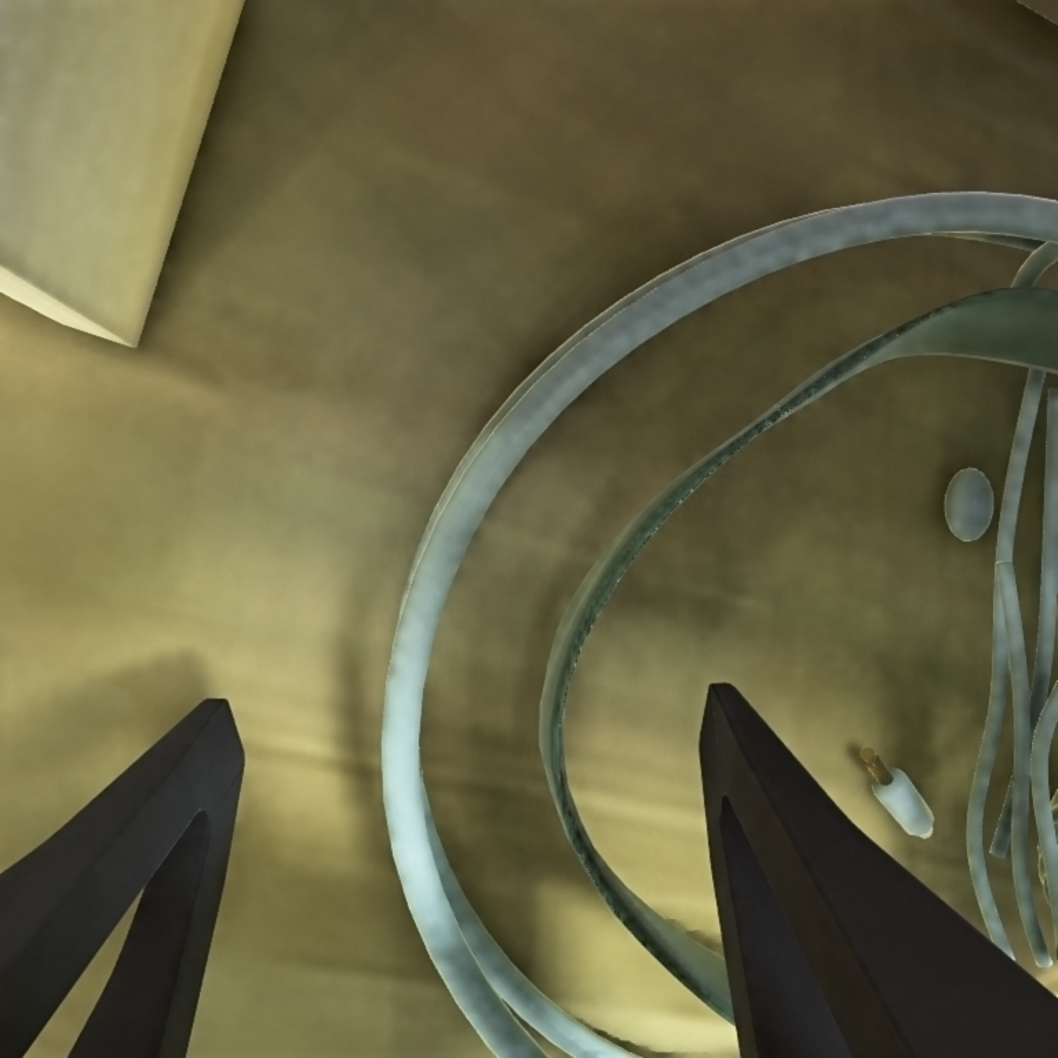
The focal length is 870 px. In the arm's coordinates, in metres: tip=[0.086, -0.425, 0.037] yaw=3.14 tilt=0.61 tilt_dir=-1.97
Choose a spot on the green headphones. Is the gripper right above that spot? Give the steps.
Green headphones: pixel (959, 328)
Spot straight below the gripper: (428, 654)
Error right in the picture: about 0.080 m
Error up in the picture: about 0.058 m
Picture right, in the arm's axes = (cos(yaw), sin(yaw)) = (cos(3.14), sin(3.14)) = (-1.000, 0.002)
Picture up, in the arm's axes = (-sin(yaw), cos(yaw)) = (-0.002, -1.000)
Move = error right * picture right + error up * picture up = 0.080 * (-1.000, 0.002) + 0.058 * (-0.002, -1.000) = (-0.080, -0.058) m
Target = tip + move = (0.086, -0.425) + (-0.080, -0.058) = (0.006, -0.483) m
Distance to move = sqrt((-0.080)^2 + (-0.058)^2) = 0.099 m
Lined up (within 0.02 m)? 0.099 >= 0.02, so no
